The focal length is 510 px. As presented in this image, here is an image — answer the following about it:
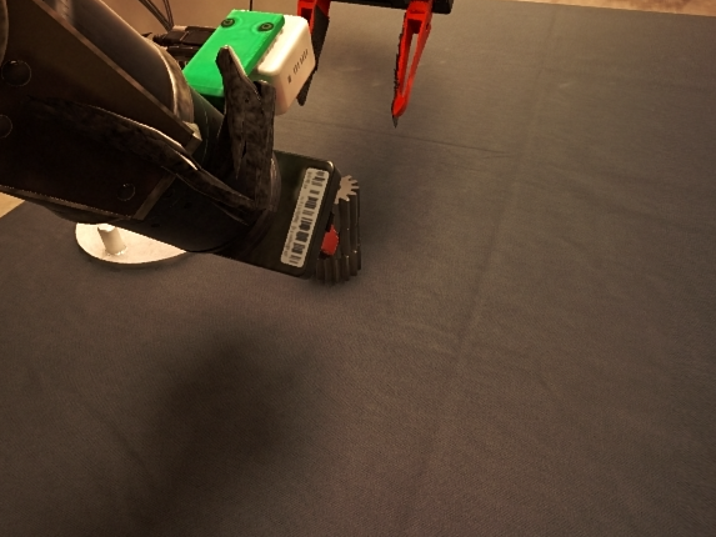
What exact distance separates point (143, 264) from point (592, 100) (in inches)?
21.85

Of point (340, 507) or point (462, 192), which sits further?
point (462, 192)

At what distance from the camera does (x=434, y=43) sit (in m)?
0.80

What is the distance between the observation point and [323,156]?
1.811 feet

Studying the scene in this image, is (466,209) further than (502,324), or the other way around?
(466,209)

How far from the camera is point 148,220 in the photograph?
173 millimetres

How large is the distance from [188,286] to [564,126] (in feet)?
1.48

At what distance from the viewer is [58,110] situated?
0.11 meters

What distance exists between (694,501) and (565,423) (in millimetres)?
72

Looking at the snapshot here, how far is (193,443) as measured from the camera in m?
0.30

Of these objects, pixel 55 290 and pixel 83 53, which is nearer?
pixel 83 53

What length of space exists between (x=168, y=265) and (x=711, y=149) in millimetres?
559

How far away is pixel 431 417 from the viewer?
0.32 meters

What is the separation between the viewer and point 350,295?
1.299ft

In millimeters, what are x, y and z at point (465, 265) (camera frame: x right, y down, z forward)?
(87, -2, 420)

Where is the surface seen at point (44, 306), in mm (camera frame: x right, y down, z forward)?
(-243, 30, 391)

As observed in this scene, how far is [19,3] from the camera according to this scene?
9.1 cm
